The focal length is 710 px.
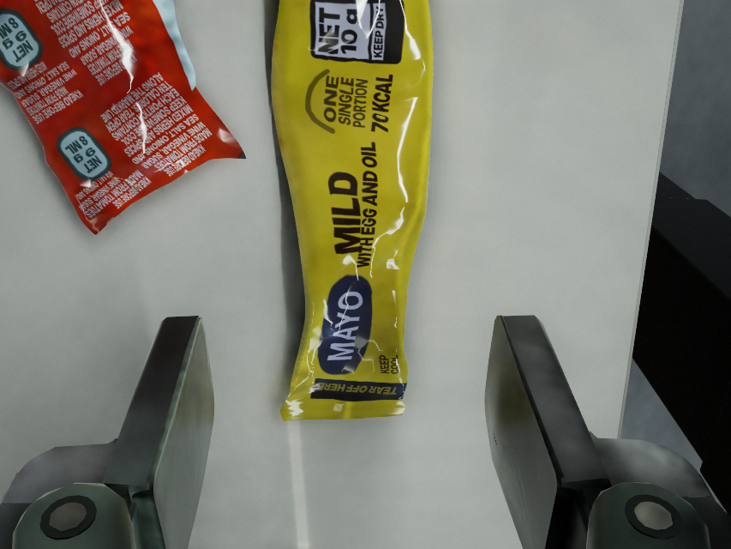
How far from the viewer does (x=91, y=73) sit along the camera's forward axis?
0.125 m

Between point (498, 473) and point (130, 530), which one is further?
point (498, 473)

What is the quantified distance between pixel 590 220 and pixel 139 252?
9.7 centimetres

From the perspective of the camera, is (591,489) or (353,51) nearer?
(591,489)

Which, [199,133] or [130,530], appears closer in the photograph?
[130,530]

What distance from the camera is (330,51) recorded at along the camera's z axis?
0.426ft

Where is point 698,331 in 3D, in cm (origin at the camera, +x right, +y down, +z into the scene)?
(18.7, 3.2, 40.5)

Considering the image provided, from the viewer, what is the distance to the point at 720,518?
3.28 inches

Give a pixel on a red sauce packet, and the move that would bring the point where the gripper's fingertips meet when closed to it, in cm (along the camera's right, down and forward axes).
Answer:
(73, 89), offset (-5.1, -4.7, 0.4)

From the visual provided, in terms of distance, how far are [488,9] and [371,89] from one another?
0.026 meters

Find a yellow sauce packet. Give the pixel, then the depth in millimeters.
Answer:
[356,93], 132 millimeters

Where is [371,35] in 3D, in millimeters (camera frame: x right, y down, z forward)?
(1, -43, 128)

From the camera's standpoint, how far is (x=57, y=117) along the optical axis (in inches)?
5.05

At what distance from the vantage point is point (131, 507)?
0.271 ft

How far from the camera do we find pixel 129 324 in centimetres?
15.9

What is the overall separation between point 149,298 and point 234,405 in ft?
0.111

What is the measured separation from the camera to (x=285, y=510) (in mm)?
185

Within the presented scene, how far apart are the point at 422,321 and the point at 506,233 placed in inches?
1.08

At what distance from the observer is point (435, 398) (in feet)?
0.559
